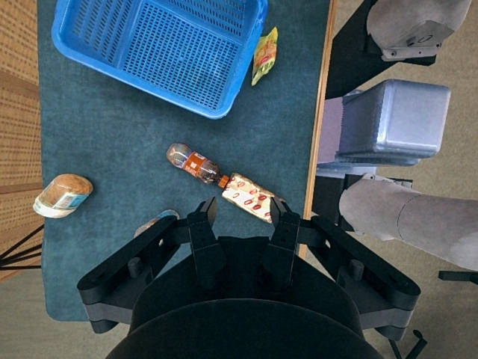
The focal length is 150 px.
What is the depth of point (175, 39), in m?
0.371
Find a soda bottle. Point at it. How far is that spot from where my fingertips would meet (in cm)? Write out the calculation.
Where the fingertips would meet: pixel (243, 206), depth ≈ 15.6 cm
Soda bottle: pixel (197, 168), depth ≈ 35.2 cm
Ahead = object depth - fingertip depth = 35.2 - 15.6 = 19.6 cm
Right of the fingertips ≈ -10.4 cm
Down from the fingertips ≈ -5.4 cm
Total distance = sqrt(ahead^2 + right^2 + down^2) = sqrt(19.6^2 + (-10.4)^2 + (-5.4)^2) = 22.8 cm
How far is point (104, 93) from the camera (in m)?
0.377
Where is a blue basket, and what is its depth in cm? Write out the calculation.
Position in the image: (68, 45)
Edge pixels: (70, 59), (251, 59)
Size in pixels = 251 - 70 = 181 px
Actual size ≈ 33.8 cm
Depth = focal length * actual size / size in pixels = 150 * 33.8 / 181 = 28.0 cm
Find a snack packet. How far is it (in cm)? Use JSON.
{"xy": [262, 66], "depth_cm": 35.1}
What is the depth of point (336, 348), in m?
0.024
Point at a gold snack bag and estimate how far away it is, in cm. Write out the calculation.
Position in the image: (260, 197)
Edge pixels: (245, 210), (259, 186)
Size in pixels = sqrt((259 - 245)^2 + (210 - 186)^2) = 28 px
Actual size ≈ 7.4 cm
Depth = focal length * actual size / size in pixels = 150 * 7.4 / 28 = 39.6 cm
